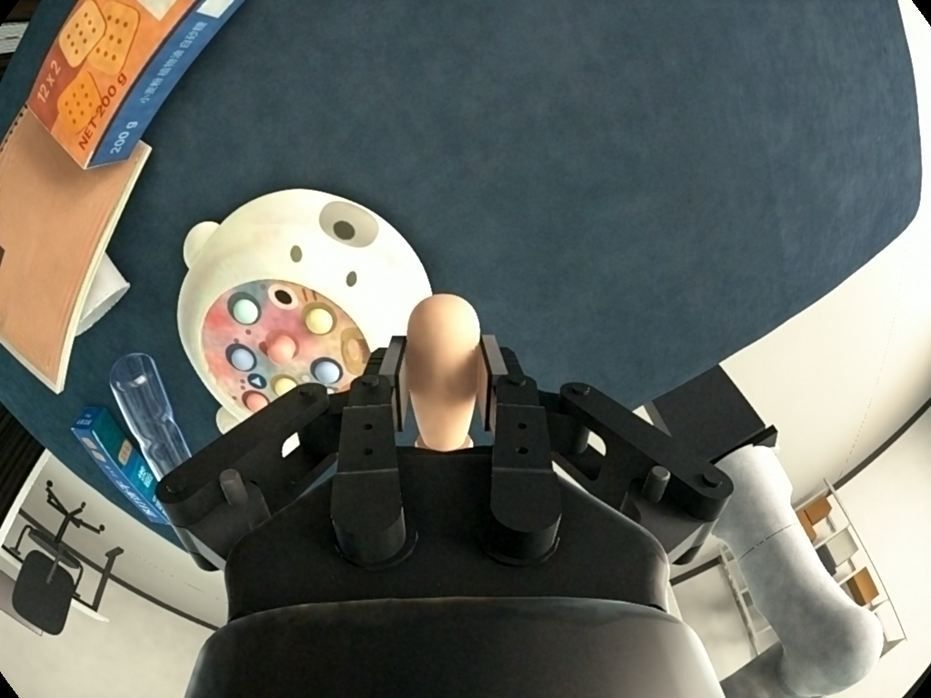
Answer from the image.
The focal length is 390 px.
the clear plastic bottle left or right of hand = Left.
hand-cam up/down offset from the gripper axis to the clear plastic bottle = 12.7cm down.
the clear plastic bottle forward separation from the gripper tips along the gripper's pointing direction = 12.5cm.
